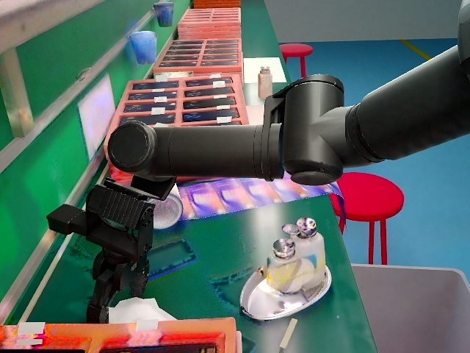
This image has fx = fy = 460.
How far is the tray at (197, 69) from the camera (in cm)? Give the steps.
Physical span ~ 37.3 cm
Opposite edges: (160, 57), (241, 55)
Apparent span = sqrt((241 - 160)**2 + (57 - 55)**2) = 81 px
Depth = focal length * physical span / apparent span = 460 * 37.3 / 81 = 211.8 cm
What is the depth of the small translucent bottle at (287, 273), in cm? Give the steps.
Physical span ~ 6.4 cm
Opposite edges: (267, 273), (302, 273)
Apparent span = 302 - 267 = 35 px
Depth = focal length * physical span / apparent span = 460 * 6.4 / 35 = 84.1 cm
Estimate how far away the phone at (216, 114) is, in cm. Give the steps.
Physical span ~ 16.1 cm
Opposite edges: (182, 118), (237, 113)
Apparent span = sqrt((237 - 182)**2 + (118 - 113)**2) = 55 px
Depth = focal length * physical span / apparent span = 460 * 16.1 / 55 = 134.7 cm
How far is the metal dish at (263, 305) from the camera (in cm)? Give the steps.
Physical span ~ 15.0 cm
Opposite edges: (241, 291), (325, 293)
Apparent span = sqrt((325 - 241)**2 + (293 - 291)**2) = 84 px
Depth = focal length * physical span / apparent span = 460 * 15.0 / 84 = 82.1 cm
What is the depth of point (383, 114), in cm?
49.0
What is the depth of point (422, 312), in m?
1.266
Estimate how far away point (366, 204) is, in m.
1.657
